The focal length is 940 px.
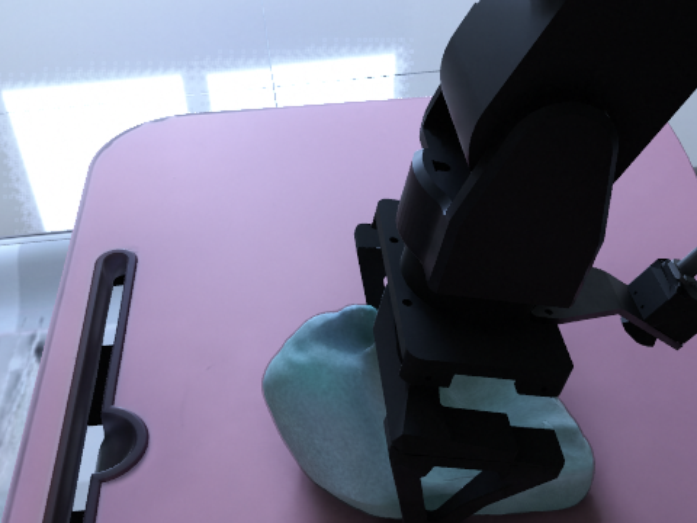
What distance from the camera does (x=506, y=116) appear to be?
1.001ft

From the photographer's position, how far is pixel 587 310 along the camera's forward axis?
378 millimetres

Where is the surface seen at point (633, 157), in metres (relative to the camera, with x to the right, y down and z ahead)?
(0.096, -0.035, 0.319)

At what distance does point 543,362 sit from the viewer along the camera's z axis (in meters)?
0.351

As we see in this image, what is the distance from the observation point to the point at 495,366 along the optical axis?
0.343 meters

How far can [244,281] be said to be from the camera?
540mm

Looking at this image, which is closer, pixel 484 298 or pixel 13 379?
pixel 484 298

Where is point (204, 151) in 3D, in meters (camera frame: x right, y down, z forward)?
(-0.098, -0.075, 0.642)

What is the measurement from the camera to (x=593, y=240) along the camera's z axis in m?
0.328

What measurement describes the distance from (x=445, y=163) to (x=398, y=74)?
940 millimetres

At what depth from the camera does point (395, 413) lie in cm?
34.5

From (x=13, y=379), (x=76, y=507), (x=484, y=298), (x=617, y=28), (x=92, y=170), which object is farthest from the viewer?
(x=13, y=379)

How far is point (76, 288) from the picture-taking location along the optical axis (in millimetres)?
541

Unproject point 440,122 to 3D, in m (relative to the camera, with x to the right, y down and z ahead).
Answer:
(0.036, -0.055, 0.372)

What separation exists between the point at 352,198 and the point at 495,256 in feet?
0.899

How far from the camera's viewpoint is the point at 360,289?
53.0 centimetres

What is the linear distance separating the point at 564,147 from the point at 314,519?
206mm

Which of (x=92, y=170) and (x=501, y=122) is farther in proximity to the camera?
(x=92, y=170)

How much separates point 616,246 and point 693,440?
14.3 cm

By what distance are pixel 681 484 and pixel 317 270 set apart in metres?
0.227

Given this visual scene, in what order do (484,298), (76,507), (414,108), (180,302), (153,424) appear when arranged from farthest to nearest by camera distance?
(76,507) → (414,108) → (180,302) → (153,424) → (484,298)

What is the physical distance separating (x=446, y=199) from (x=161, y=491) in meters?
0.200

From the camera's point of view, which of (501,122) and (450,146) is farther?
(450,146)
